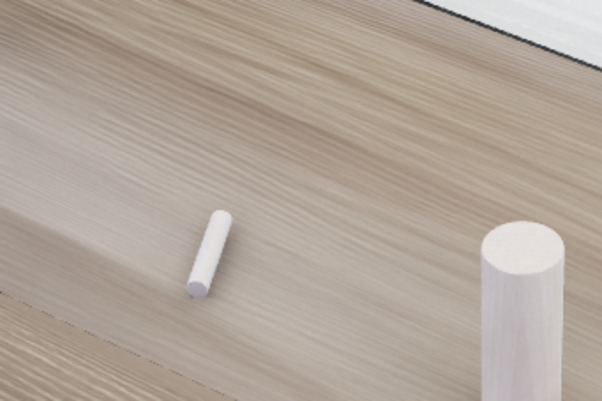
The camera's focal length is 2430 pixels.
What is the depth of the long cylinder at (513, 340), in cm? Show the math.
True size ≈ 2.9 cm
Endpoints: (482, 340), (561, 340)
Size in pixels = 561 − 482 = 79 px
Distance = focal length × true size ÷ size in pixels = 2430 × 2.9 ÷ 79 = 89.2 cm
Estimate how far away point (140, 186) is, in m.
1.053
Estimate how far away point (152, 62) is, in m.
1.127
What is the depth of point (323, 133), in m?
1.082
